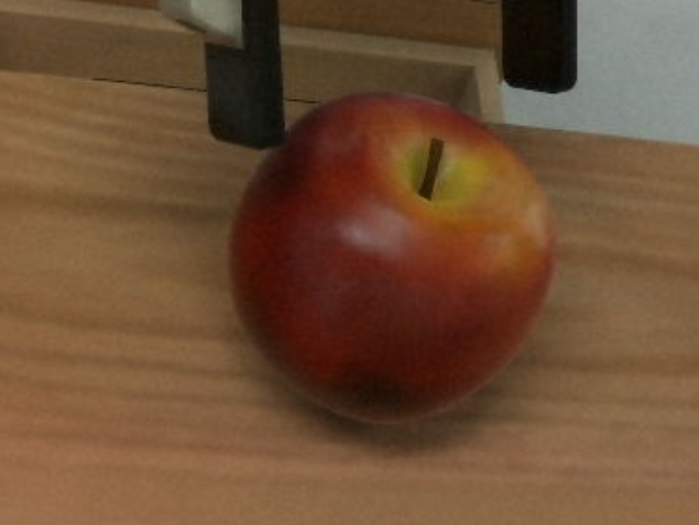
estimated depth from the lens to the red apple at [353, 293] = 31 centimeters
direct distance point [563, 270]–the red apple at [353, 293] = 12 centimeters
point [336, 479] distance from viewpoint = 35 centimeters
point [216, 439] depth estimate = 35 centimeters
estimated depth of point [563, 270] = 41 centimeters
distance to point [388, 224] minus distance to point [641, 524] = -6 centimeters
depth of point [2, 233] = 37 centimeters
